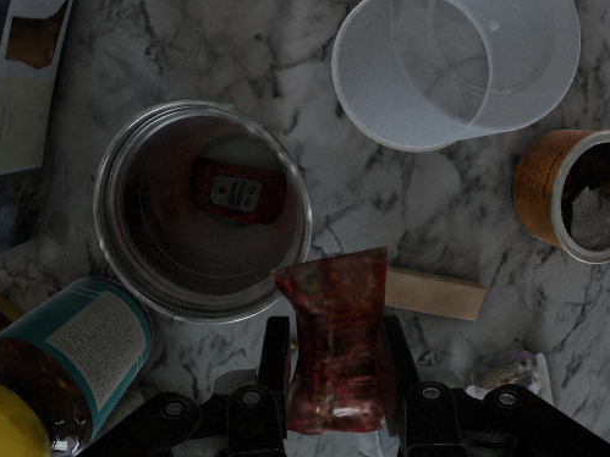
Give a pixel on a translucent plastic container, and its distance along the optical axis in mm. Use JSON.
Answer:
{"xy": [413, 40], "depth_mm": 161}

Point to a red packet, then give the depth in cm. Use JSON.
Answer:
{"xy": [339, 402], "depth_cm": 15.1}

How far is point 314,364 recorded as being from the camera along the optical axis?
0.489ft

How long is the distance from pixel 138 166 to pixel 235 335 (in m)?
0.162

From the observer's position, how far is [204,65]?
29.5cm

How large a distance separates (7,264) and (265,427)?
324mm

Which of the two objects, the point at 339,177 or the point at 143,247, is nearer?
the point at 143,247

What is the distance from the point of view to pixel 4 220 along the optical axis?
266 millimetres

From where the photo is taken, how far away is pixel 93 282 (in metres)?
0.309

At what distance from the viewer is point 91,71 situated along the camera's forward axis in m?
0.295

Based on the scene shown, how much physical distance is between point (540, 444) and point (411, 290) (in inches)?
8.77

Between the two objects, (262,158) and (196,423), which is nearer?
(196,423)

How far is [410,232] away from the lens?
1.048ft

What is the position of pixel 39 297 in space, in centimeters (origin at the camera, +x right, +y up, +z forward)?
(-21.0, -6.4, 33.3)

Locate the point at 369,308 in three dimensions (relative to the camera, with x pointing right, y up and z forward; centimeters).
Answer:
(2.1, -2.6, 15.1)

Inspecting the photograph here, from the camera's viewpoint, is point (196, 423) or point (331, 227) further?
point (331, 227)

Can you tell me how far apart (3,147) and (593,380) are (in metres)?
0.490

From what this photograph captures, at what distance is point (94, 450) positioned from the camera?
0.289ft

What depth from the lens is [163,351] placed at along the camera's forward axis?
340 mm
